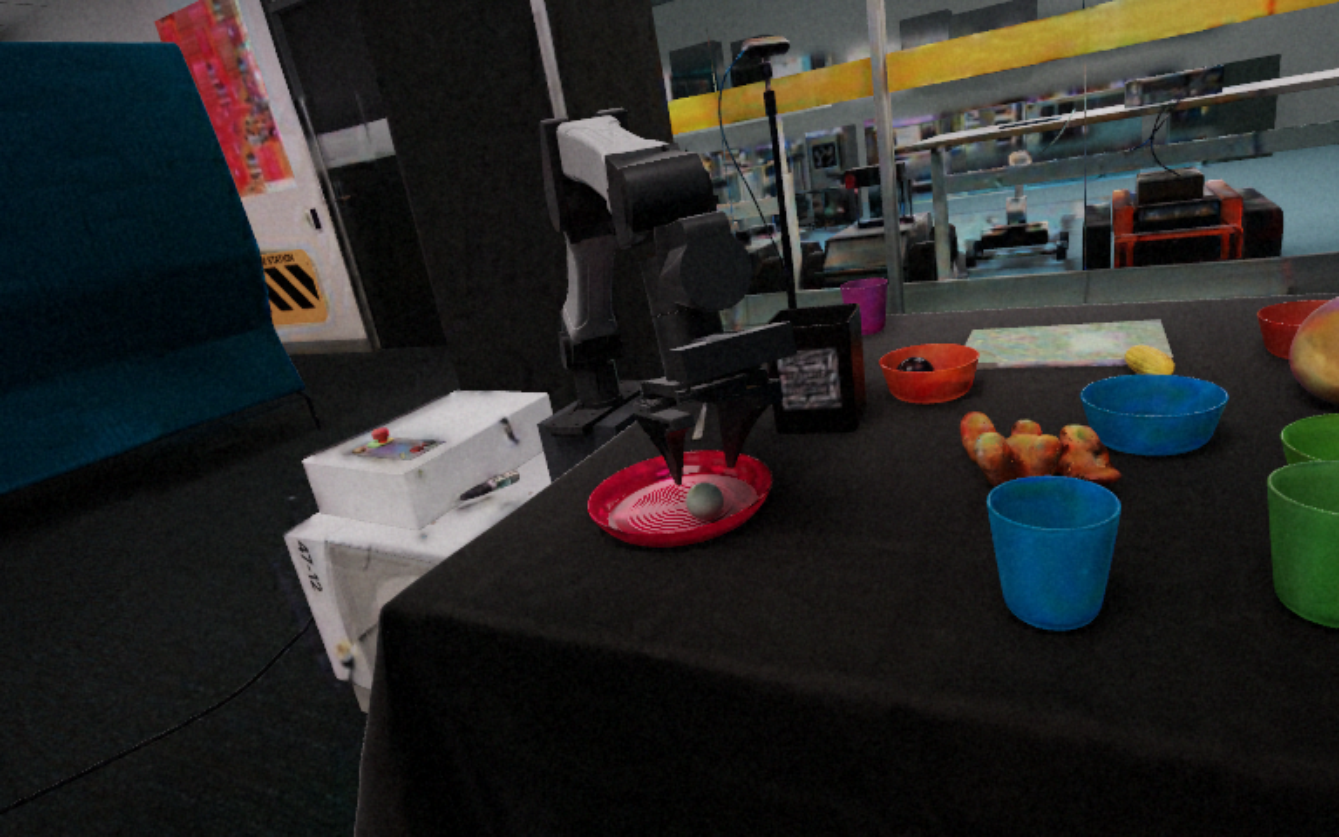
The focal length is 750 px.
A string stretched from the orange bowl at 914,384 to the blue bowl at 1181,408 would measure 10.4 inches.
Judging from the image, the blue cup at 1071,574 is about 4.0 inches long.
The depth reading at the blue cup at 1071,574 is 18.1 inches.
